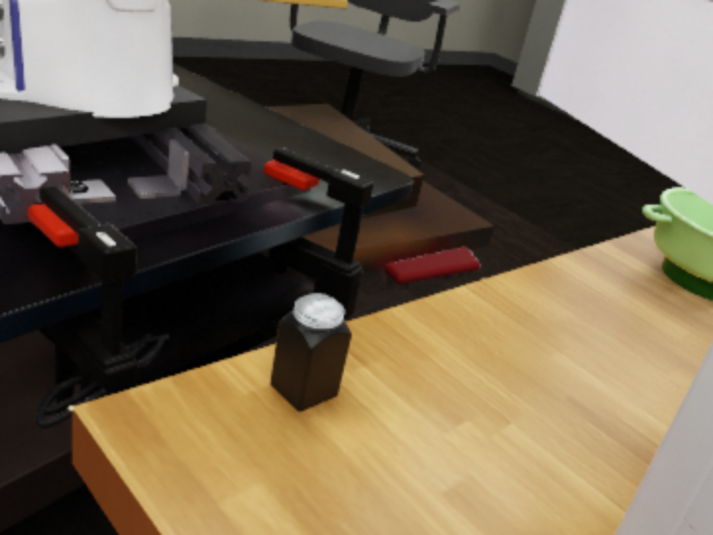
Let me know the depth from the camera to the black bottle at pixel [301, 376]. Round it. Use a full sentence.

From where the picture was taken, the black bottle at pixel [301, 376] is about 44 cm away.

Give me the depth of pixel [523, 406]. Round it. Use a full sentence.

Pixel [523, 406] is at a depth of 49 cm.

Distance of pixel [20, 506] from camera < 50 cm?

no

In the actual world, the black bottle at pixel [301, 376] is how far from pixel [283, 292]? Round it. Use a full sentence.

A straight line from the black bottle at pixel [301, 376] to pixel [283, 292] would be 31 cm long.

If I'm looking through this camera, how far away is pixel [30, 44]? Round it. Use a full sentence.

Measured from the camera, pixel [30, 44] is 59 cm away.

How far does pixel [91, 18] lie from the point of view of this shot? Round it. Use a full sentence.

Pixel [91, 18] sits 59 cm from the camera.

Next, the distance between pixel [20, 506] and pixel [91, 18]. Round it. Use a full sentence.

Measured point to point, pixel [20, 506] and pixel [91, 18] are 76 cm apart.

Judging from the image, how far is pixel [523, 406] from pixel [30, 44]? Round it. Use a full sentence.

A string stretched from pixel [523, 406] to pixel [30, 44] would measure 47 cm.

